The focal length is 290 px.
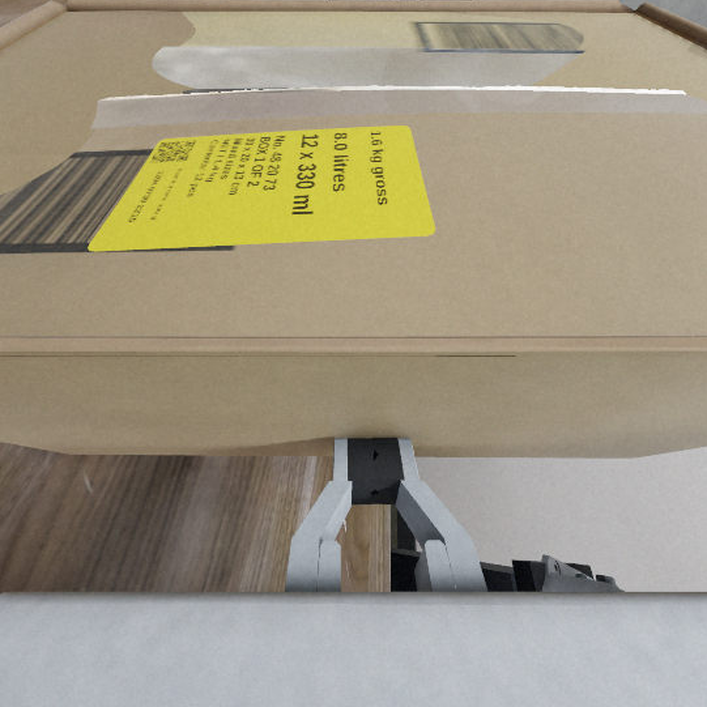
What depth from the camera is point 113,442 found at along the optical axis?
0.423 ft

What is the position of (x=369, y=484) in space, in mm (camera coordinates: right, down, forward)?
(5, 41, 105)

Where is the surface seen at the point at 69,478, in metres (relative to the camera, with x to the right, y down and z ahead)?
(-0.190, 0.078, 0.200)

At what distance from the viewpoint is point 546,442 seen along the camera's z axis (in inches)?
4.99

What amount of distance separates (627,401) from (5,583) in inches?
11.91

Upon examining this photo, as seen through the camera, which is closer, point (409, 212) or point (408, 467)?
point (409, 212)

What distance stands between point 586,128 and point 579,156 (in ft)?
0.058

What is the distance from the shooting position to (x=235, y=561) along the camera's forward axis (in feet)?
0.816

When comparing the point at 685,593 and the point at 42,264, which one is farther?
the point at 685,593

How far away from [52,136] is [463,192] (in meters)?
0.127

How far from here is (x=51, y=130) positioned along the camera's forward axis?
82 mm

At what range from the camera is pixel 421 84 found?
3.84 inches

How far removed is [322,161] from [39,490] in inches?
10.30

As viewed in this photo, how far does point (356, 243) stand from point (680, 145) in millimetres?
101

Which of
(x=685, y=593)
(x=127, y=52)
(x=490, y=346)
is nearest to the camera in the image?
(x=490, y=346)

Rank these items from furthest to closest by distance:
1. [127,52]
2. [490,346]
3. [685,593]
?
1. [127,52]
2. [685,593]
3. [490,346]

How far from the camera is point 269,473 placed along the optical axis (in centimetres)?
28.5

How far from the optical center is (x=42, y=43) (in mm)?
110

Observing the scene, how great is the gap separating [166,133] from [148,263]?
0.189 feet

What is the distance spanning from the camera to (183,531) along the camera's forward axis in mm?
232

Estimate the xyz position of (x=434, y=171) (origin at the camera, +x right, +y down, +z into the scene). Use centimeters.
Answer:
(2.1, -4.9, 7.0)

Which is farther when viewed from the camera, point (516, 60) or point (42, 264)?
point (516, 60)

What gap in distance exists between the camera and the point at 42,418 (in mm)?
92
